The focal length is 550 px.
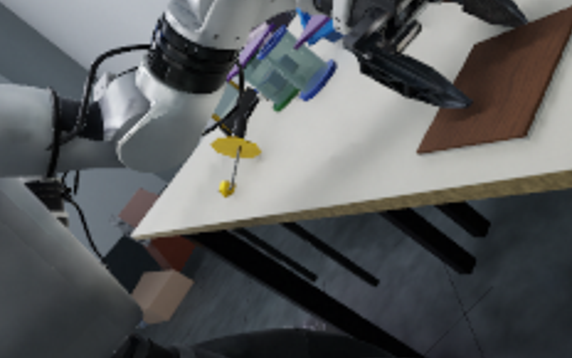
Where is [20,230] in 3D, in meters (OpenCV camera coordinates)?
(-0.195, 0.035, 0.499)

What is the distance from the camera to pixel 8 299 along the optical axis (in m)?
0.491

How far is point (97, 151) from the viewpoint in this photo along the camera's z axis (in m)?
0.474

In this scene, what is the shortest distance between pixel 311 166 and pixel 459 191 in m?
0.258

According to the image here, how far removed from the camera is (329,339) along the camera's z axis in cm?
80.8

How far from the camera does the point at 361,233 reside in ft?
7.047

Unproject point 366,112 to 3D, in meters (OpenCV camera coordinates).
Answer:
(0.079, -0.065, 0.530)

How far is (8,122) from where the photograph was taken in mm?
431

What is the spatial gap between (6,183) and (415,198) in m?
0.336

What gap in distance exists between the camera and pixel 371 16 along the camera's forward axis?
0.354m

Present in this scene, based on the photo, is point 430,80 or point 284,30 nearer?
point 430,80

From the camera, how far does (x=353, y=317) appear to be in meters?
1.297

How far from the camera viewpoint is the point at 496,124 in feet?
0.994

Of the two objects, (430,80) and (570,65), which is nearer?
(570,65)

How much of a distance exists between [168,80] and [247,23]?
73mm

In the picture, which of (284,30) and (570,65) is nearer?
(570,65)

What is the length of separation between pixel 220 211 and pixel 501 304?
834mm

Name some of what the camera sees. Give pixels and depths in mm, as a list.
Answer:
- jar (282, 48): 719 mm
- yellow octagonal utensil (237, 144): 763 mm
- flat board (499, 97): 318 mm
